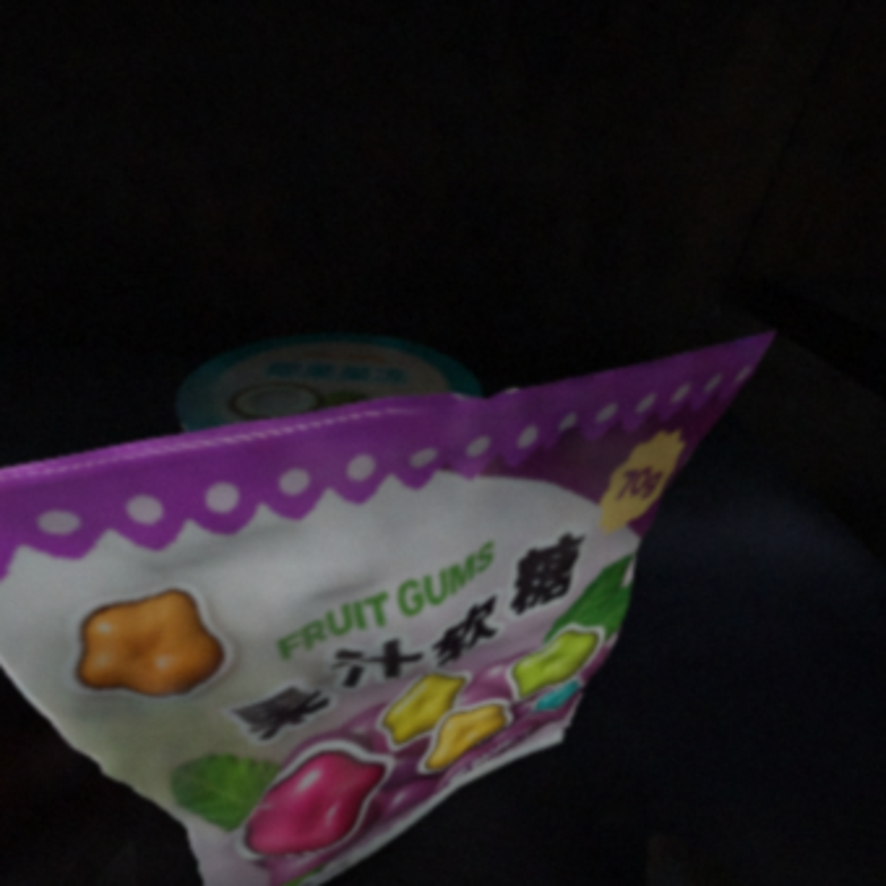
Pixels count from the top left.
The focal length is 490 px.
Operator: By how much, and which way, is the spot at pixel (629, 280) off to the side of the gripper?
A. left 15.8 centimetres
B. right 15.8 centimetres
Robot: B. right 15.8 centimetres
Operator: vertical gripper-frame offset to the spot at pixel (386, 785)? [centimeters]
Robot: Up 0.2 centimetres
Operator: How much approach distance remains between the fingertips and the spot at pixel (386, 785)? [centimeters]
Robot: 1.7 centimetres
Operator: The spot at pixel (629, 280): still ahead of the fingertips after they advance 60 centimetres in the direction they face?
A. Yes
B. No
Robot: B. No
